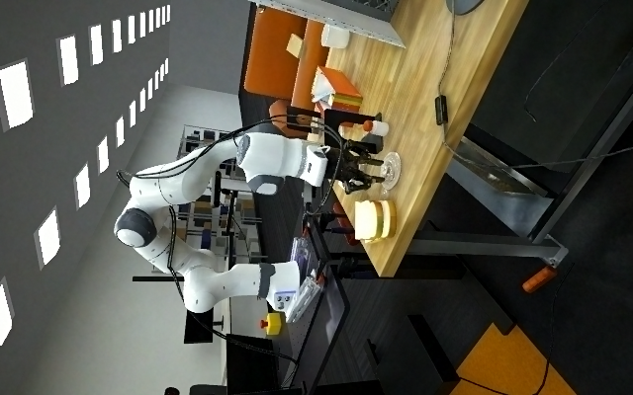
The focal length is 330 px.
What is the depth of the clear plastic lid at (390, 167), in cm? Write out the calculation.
Real span ≈ 9.9 cm
Endpoints: (390, 152), (390, 190)
Span in pixels = 190 - 152 = 38 px
Depth = focal length × real span / span in pixels = 330 × 9.9 / 38 = 86.0 cm
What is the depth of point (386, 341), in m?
2.085
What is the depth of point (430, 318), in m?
1.719
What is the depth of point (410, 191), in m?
0.768
